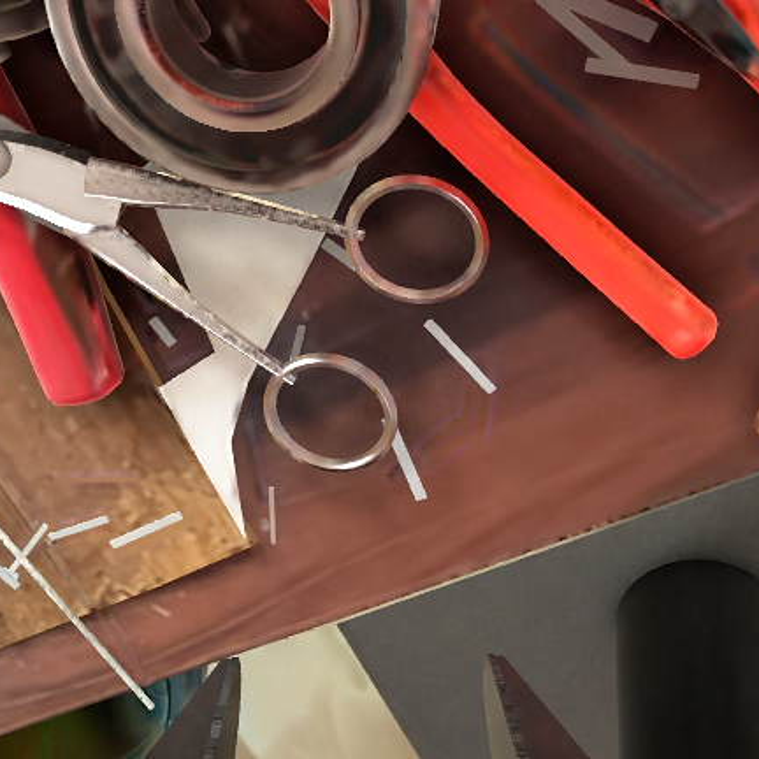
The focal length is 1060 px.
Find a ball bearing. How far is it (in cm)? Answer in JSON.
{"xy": [280, 132], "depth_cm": 17.8}
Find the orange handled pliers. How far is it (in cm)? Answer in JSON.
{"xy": [659, 303], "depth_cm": 18.8}
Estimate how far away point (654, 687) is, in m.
0.707
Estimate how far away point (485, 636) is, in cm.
88.5
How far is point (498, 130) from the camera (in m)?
0.187
